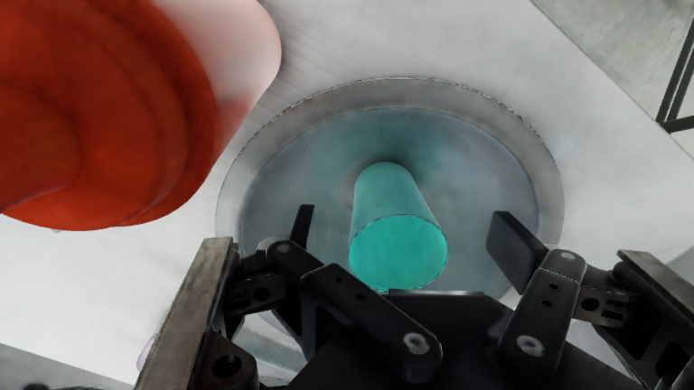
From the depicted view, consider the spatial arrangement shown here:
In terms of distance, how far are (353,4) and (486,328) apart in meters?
0.108

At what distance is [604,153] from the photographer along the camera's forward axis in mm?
137

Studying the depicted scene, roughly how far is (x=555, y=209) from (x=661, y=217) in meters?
0.054

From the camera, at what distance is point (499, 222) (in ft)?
0.498

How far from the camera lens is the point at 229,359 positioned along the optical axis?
7.2cm

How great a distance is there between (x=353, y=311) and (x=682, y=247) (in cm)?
18.4

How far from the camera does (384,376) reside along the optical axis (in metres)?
0.071

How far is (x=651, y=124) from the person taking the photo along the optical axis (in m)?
0.131

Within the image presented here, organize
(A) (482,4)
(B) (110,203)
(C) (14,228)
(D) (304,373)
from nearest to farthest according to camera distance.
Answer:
(B) (110,203), (D) (304,373), (A) (482,4), (C) (14,228)

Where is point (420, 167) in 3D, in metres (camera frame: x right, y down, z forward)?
(0.046, -0.017, 0.205)

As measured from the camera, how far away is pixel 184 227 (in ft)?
0.512

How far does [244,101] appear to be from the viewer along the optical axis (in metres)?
0.063

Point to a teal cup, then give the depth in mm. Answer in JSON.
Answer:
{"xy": [385, 224], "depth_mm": 212}

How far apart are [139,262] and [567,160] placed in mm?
207

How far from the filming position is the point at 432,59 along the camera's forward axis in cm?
11.9

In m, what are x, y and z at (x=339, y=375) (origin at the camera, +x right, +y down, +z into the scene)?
(-0.002, 0.040, 0.072)

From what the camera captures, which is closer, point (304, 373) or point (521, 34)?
point (304, 373)

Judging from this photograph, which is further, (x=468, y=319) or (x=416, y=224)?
(x=416, y=224)
